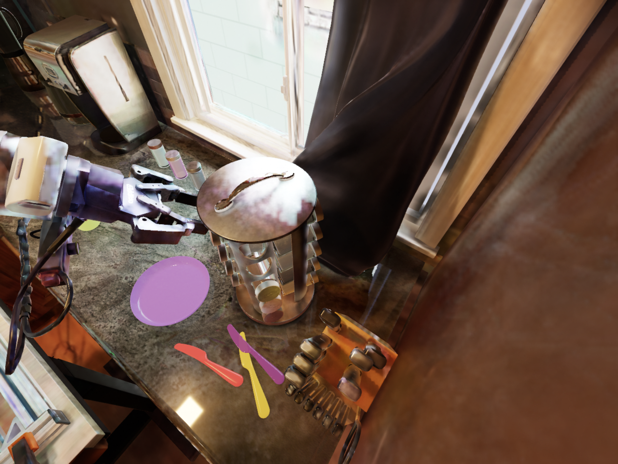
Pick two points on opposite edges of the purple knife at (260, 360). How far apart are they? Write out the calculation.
Real span ≈ 16.9 cm
Edge pixels: (227, 329), (283, 382)
Span in pixels = √((283 - 227)² + (382 - 329)²) = 77 px
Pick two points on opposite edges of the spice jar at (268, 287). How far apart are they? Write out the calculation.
Real span ≈ 4.3 cm
Edge pixels: (255, 293), (278, 284)
Span in pixels = √((278 - 255)² + (293 - 284)²) = 25 px
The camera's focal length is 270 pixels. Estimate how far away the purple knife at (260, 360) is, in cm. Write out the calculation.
Depth = focal length · real span / span in pixels = 270 · 16.9 / 77 = 59.3 cm
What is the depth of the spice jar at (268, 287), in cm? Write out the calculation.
Depth = focal length · real span / span in pixels = 270 · 4.3 / 25 = 46.4 cm
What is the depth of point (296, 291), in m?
0.594
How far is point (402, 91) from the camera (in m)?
0.407
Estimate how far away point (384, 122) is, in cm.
45.6
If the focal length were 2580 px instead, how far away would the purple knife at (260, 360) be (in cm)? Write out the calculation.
Depth = focal length · real span / span in pixels = 2580 · 16.9 / 77 = 566.3 cm
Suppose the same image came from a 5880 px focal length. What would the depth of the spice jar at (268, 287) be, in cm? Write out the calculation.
Depth = focal length · real span / span in pixels = 5880 · 4.3 / 25 = 1011.4 cm
